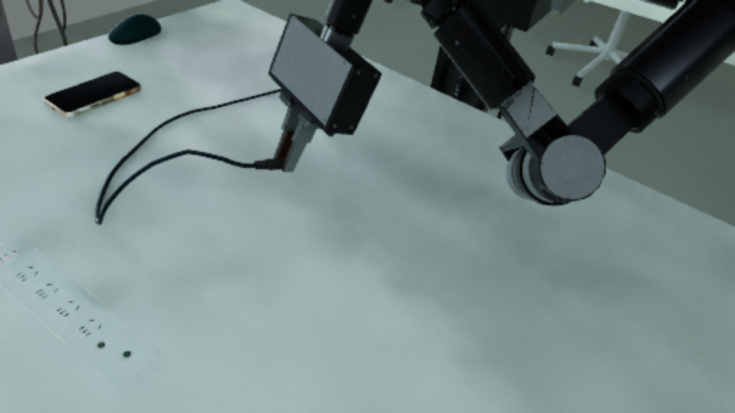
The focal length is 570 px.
the white power strip at (38, 286) camera distance: 69.9 centimeters
the black usb cable at (180, 154) distance from viewpoint: 67.6 centimeters
camera depth of the dark mouse at (122, 35): 116.9 centimeters
